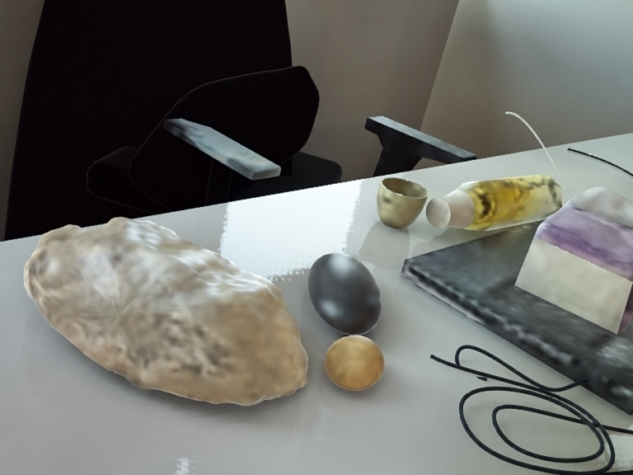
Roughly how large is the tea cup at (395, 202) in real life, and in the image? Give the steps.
Real size ≈ 5.1 cm
Edge pixels: (376, 196), (421, 211)
Apparent size = √((421 − 376)² + (211 − 196)²) = 47 px
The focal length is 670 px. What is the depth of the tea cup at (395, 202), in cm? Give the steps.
Depth = focal length × real size ÷ apparent size = 670 × 5.1 ÷ 47 = 72.7 cm
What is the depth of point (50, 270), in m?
0.415
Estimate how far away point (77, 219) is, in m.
1.526
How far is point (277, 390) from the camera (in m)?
0.427
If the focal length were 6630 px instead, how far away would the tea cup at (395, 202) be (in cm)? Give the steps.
Depth = focal length × real size ÷ apparent size = 6630 × 5.1 ÷ 47 = 719.4 cm
